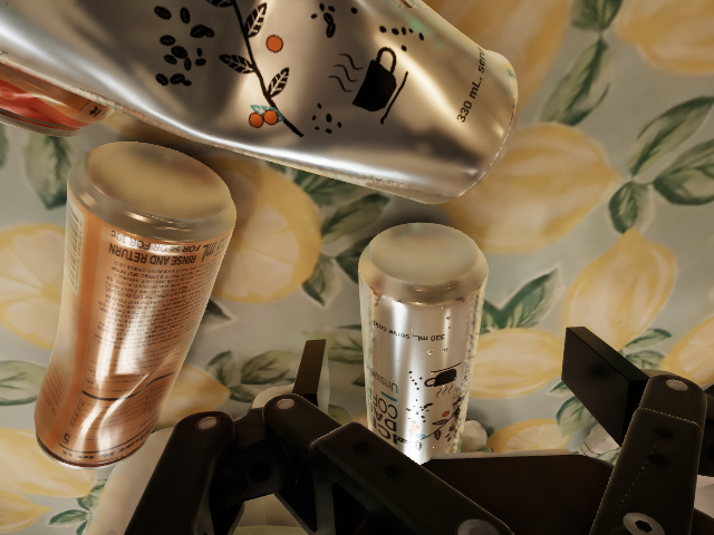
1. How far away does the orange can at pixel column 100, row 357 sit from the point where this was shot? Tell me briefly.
Around 16.6 centimeters.
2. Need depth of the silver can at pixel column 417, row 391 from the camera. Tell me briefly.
The camera is 19.8 centimeters from the silver can at pixel column 417, row 391.
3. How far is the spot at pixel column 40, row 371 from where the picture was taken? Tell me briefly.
Its depth is about 24.0 centimeters.
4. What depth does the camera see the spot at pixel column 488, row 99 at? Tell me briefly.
Around 12.6 centimeters.
